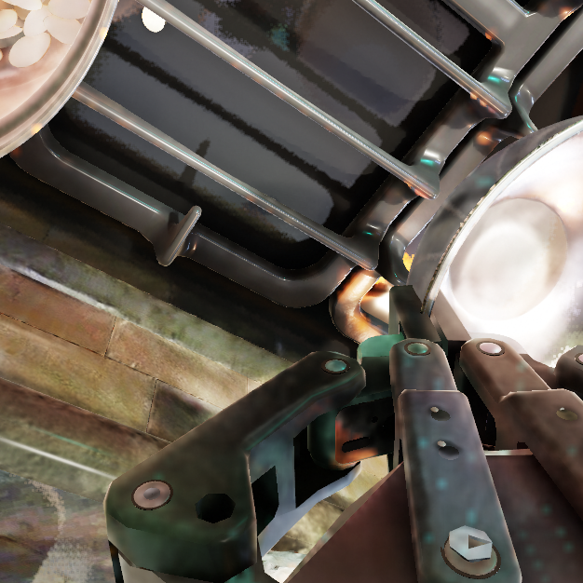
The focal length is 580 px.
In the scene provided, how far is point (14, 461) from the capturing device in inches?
8.81

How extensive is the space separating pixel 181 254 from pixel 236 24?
0.414 feet

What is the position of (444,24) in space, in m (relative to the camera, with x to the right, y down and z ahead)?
(0.080, -0.139, 0.303)

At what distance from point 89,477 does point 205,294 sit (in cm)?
16.9

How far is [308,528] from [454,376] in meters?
0.174

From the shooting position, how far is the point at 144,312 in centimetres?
39.4

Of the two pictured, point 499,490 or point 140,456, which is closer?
point 499,490

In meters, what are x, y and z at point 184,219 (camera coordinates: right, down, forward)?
(-0.055, -0.037, 0.298)

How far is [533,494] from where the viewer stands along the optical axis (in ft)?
0.290

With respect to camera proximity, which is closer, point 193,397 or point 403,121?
point 403,121

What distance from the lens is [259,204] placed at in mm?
291

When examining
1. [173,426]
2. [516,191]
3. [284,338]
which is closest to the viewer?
[516,191]

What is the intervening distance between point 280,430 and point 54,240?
0.295 metres

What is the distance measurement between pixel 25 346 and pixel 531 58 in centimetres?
31.5

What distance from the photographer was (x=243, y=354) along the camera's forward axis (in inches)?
16.56

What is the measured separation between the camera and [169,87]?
0.309m

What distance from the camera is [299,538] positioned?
0.895 feet

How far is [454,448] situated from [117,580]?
0.057 m

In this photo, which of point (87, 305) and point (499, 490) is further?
point (87, 305)

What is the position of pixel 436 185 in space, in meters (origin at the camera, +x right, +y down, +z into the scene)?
(0.074, -0.054, 0.300)

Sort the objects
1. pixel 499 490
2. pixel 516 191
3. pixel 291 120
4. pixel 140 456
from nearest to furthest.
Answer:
pixel 499 490
pixel 516 191
pixel 140 456
pixel 291 120

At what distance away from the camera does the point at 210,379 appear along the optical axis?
40.6cm

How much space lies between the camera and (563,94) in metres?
0.328
